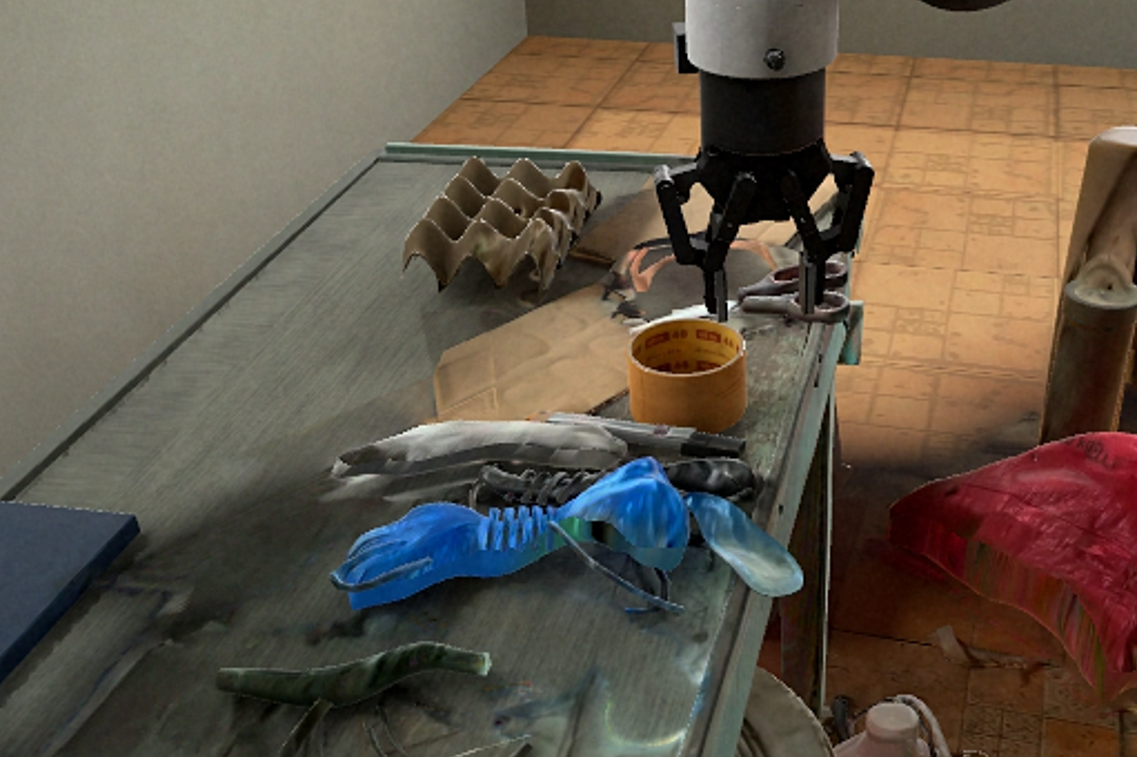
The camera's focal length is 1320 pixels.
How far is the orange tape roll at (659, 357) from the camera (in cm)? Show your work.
Actual size ≈ 7.6 cm
Edges: (628, 376), (744, 376)
Size in the image = 744 - 628 = 116 px
Distance from the camera = focal length * actual size / size in the image = 1320 * 7.6 / 116 = 86.5 cm
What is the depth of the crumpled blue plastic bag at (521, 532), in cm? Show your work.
Actual size ≈ 22.7 cm
Edges: (371, 531), (771, 536)
Size in the image = sqrt((771 - 371)^2 + (536 - 531)^2) = 400 px
Distance from the camera = focal length * actual size / size in the image = 1320 * 22.7 / 400 = 74.9 cm
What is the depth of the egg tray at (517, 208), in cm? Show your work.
Actual size ≈ 12.9 cm
Edges: (418, 221), (580, 231)
Size in the image = sqrt((580 - 418)^2 + (231 - 221)^2) = 162 px
Distance from the camera = focal length * actual size / size in the image = 1320 * 12.9 / 162 = 105.1 cm
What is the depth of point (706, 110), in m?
0.776
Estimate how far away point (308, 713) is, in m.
0.644
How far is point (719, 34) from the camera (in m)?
0.733
